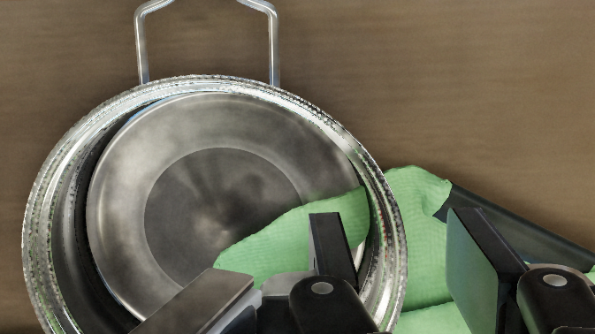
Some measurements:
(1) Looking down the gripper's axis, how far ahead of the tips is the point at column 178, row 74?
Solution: About 3.6 centimetres along the axis.
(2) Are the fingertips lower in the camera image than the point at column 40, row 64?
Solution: Yes.
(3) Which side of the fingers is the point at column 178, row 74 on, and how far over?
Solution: Maybe 5.6 centimetres left.
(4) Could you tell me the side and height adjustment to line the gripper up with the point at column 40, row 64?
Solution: I'd say 9.5 centimetres left and 3.8 centimetres up.
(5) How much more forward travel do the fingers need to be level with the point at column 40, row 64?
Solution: 3.6 centimetres from the fingertips.
